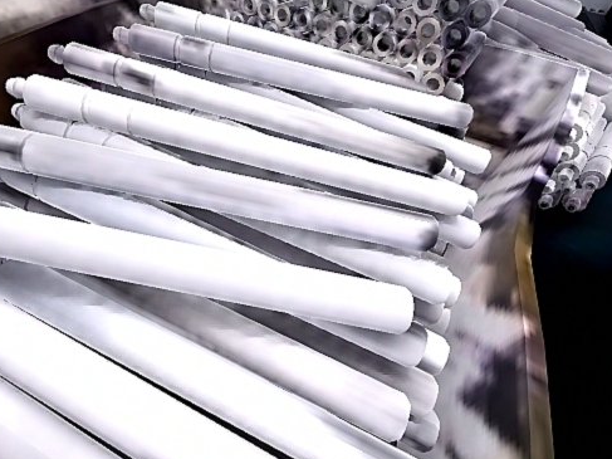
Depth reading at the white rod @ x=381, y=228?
Around 3.7 inches
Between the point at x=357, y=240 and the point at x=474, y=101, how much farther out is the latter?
Around 3.6 inches
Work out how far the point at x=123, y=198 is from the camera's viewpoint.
Around 3.8 inches
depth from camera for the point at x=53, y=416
Around 2.5 inches
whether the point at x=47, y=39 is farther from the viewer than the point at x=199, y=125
Yes
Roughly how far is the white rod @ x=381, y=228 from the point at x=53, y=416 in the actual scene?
Around 3.0 inches
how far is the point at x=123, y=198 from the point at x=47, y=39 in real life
Around 3.7 inches
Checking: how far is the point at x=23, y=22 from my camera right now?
Around 5.2 inches
